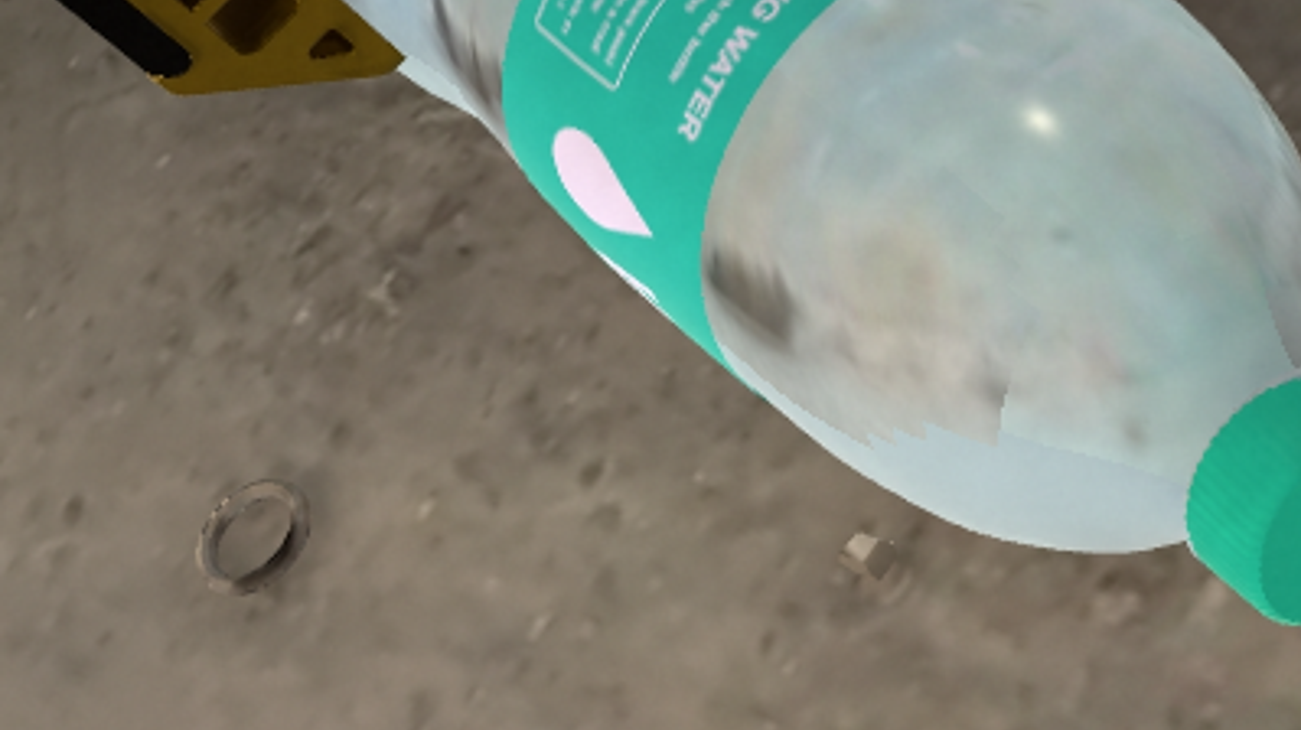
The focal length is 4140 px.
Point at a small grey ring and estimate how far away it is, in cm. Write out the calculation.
Position in the image: (210, 549)
Edges: (205, 586), (302, 489)
Apparent size = sqrt((302 - 205)^2 + (586 - 489)^2) = 137 px
Real size ≈ 2.3 cm
Depth = focal length * real size / apparent size = 4140 * 2.3 / 137 = 69.5 cm
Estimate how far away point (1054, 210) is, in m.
0.555
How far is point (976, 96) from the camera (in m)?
0.565
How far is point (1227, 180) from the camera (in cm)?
56.0
